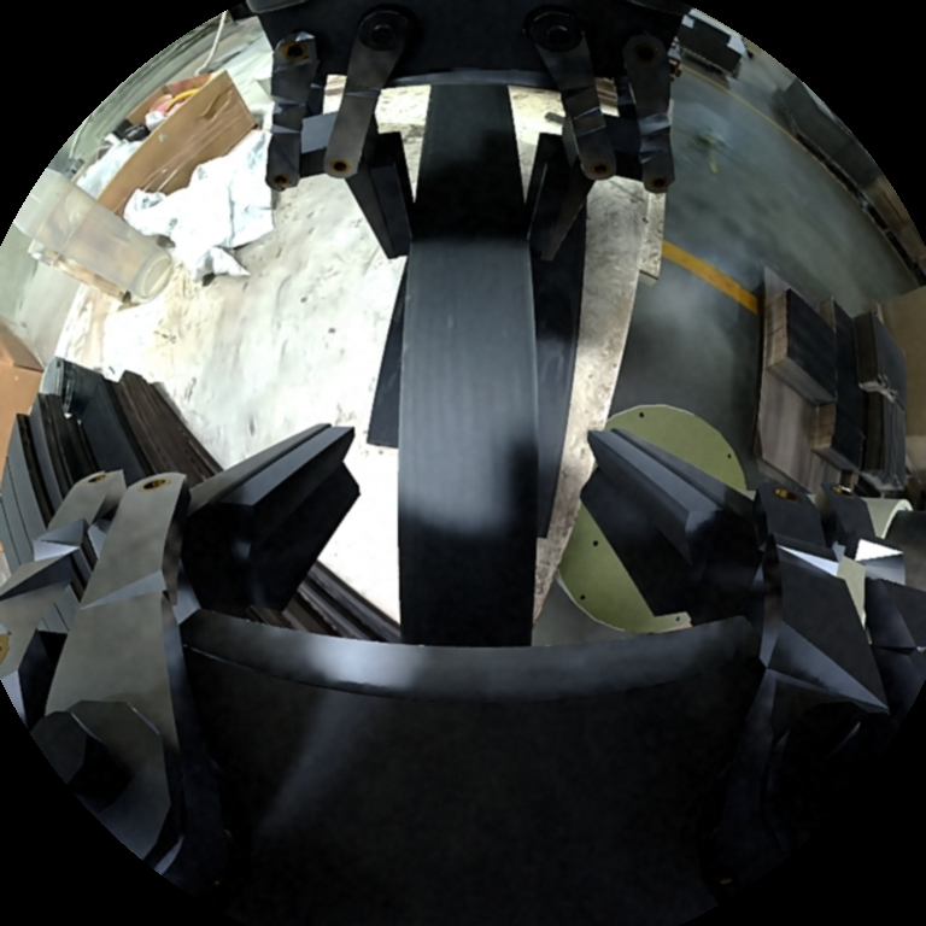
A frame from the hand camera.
Question: Identify the one nearer the gripper fingertips: the white rag seen at (x=195, y=218) or the black board seen at (x=487, y=488).
Answer: The black board.

Question: What depth does the camera see the tall cloudy plastic bottle seen at (x=140, y=263) at?
Answer: About 9.0 in.

Question: How far sideways, vertically and forward or back is the spot at pixel (x=303, y=248) from the tool tip?
Answer: Left: 6.5 in; up: 5.7 in; forward: 8.9 in.

Question: Which way to the dark board seen at (x=150, y=453) from the tool tip, left or right?
Answer: Left.

Question: What left/right and up/down correction puts the tall cloudy plastic bottle seen at (x=140, y=263) dead ahead of the jaws?
Answer: Left: 14.4 in; up: 6.7 in.

